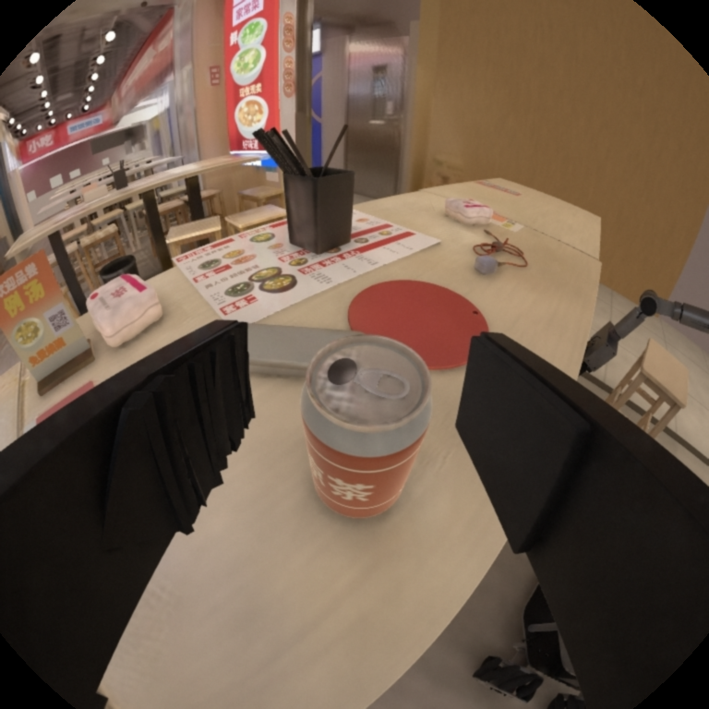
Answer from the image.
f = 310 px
Prompt: Along the gripper's forward direction, how far do the fingertips have left to the menu stand card at pixel <31, 321>? [cm] Just the number.
Response: 14

Prompt: Estimate the sideways and vertical offset of the drink can from the gripper's line of sight. [cm]
Response: left: 0, down: 3

Prompt: Self-check: in my camera frame, up or down to aim at the spot at <216, 605>?
Response: down

